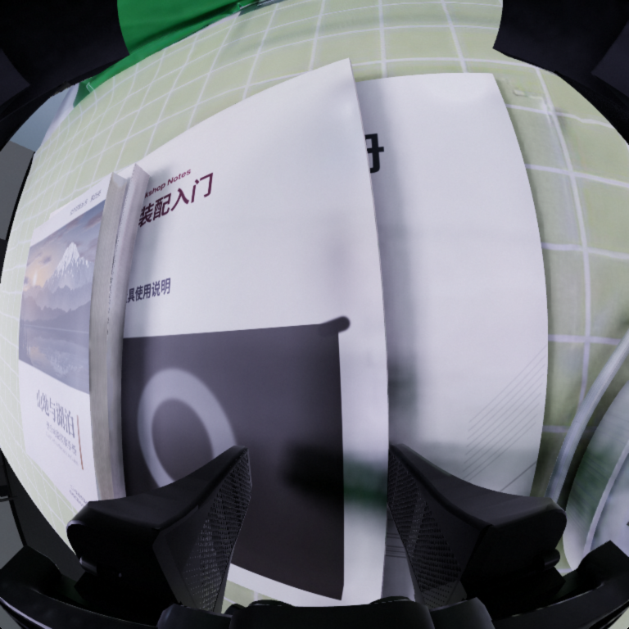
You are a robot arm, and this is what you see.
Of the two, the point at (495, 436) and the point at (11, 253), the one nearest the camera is the point at (495, 436).
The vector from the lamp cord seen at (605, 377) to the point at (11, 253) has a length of 0.715 metres.
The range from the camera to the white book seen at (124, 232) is 0.163 metres.
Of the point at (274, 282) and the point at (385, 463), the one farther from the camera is the point at (274, 282).
